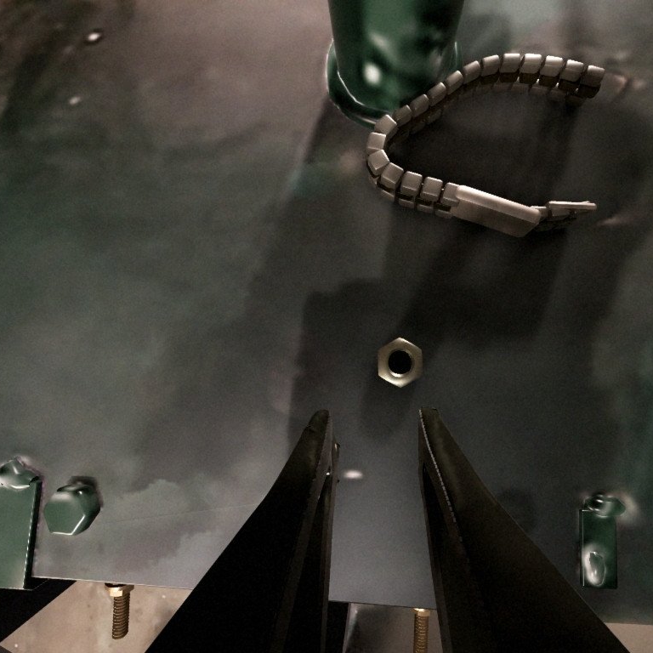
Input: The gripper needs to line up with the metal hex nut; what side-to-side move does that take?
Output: Right 5 millimeters
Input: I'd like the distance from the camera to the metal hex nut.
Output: 123 millimeters
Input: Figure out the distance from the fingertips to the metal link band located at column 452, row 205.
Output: 76 millimeters
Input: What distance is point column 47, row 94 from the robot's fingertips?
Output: 186 millimeters
